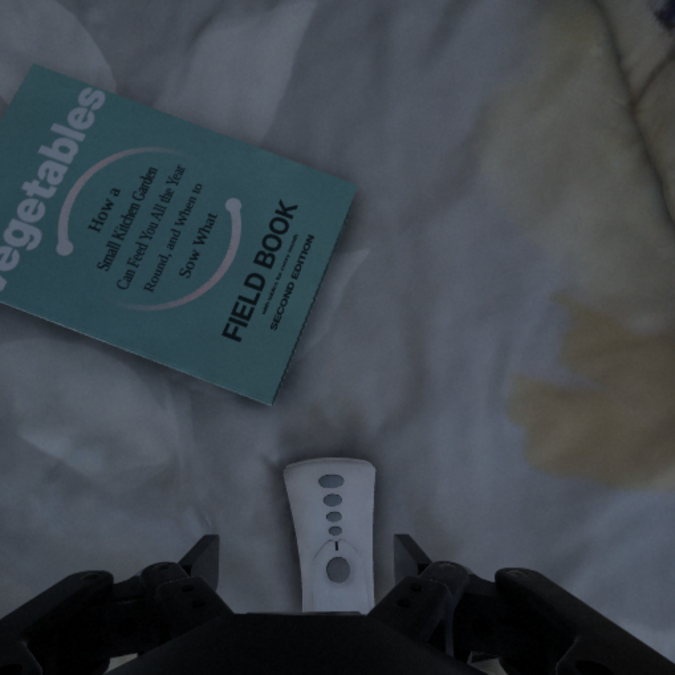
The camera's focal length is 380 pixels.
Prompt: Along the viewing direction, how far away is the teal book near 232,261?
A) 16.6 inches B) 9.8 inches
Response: B

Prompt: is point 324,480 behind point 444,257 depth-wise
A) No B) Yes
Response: A

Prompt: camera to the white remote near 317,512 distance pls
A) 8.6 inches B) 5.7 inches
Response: A

